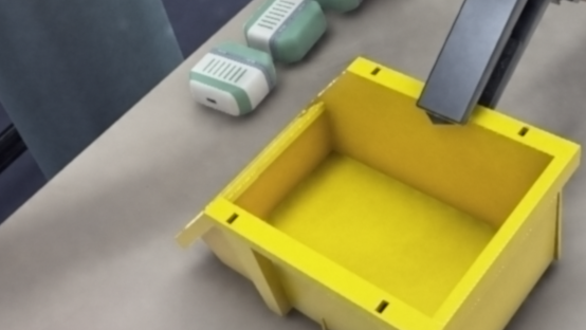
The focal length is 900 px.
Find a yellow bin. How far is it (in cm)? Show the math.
Position in the image: (445, 227)
Edge pixels: (283, 130), (526, 296)
Size in pixels = sqrt((526 - 283)**2 + (296 - 130)**2) = 294 px
Actual size ~ 15.0 cm
Depth = focal length * actual size / size in pixels = 900 * 15.0 / 294 = 45.9 cm
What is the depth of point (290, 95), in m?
0.558
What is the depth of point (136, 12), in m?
0.788
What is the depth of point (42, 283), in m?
0.486
